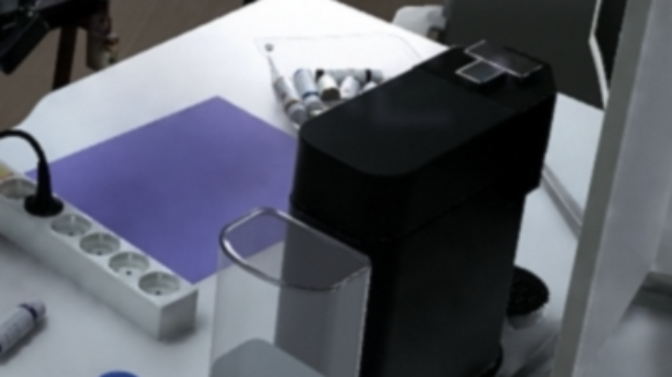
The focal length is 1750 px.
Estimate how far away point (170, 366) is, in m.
1.567
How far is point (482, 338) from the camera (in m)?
1.549
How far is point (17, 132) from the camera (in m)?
1.705
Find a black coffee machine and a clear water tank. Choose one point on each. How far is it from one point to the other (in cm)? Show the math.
Black coffee machine: at (438, 202), depth ≈ 139.1 cm
Clear water tank: at (314, 335), depth ≈ 131.7 cm
Offset in the image plane ≈ 13.6 cm
Depth offset = 139.1 − 131.7 = 7.4 cm
Total distance = √(offset in the image plane² + depth offset²) = √(13.6² + 7.4²) = 15.5 cm
